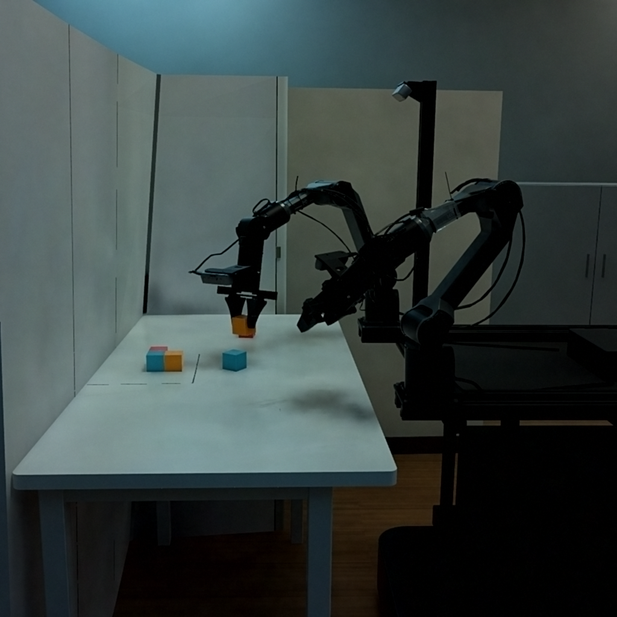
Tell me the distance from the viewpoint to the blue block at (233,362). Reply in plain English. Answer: 1.70 m from the camera.
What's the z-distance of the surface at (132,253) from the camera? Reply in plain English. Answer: Maybe 2.02 m.
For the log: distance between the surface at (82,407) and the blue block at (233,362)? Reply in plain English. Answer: ~0.37 m
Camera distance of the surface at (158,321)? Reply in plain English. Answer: Somewhere near 2.22 m.
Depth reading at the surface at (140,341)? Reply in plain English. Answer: It's roughly 1.98 m from the lens.
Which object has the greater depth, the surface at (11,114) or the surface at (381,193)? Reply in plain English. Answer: It's the surface at (381,193).
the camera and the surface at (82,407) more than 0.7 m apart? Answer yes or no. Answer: Yes
